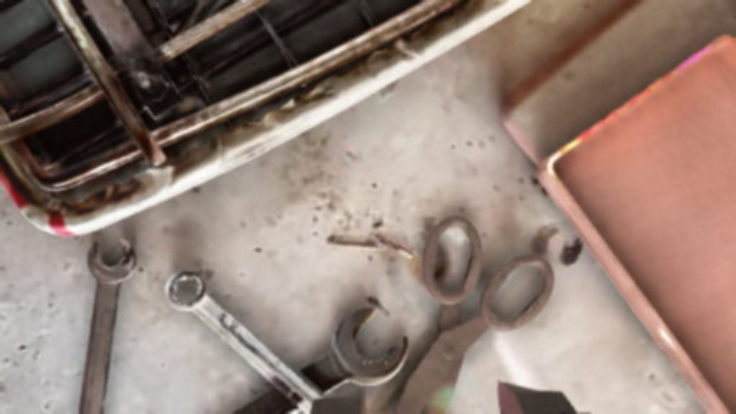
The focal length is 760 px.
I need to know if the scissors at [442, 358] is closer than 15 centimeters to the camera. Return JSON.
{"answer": false}
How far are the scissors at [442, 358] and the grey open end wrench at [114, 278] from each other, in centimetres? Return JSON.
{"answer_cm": 15.4}
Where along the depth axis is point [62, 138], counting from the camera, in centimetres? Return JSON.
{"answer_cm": 32.6}
